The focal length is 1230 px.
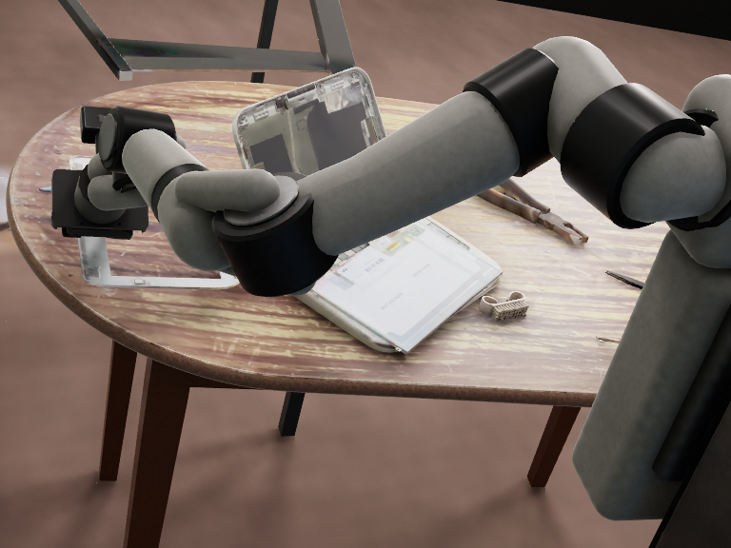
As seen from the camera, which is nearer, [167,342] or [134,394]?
[167,342]

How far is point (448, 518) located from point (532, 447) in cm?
29.7

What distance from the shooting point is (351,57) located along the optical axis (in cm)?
220.1

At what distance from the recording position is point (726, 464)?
0.991m

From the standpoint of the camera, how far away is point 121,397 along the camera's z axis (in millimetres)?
2050

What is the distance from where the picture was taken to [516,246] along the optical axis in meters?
1.665

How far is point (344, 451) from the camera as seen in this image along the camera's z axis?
2356mm

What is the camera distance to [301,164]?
4.973 feet

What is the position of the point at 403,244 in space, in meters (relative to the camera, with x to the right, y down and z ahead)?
(0.048, -0.038, 1.562)

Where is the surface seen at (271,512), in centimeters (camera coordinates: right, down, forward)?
(-16.7, 42.4, 219.1)

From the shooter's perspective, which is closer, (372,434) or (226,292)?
(226,292)

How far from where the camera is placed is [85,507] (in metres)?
2.108

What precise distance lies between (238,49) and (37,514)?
0.865 metres

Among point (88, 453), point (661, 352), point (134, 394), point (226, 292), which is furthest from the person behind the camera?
point (134, 394)

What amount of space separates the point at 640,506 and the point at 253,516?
3.845 feet

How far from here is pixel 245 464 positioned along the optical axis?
7.452 ft

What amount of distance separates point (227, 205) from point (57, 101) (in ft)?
7.714
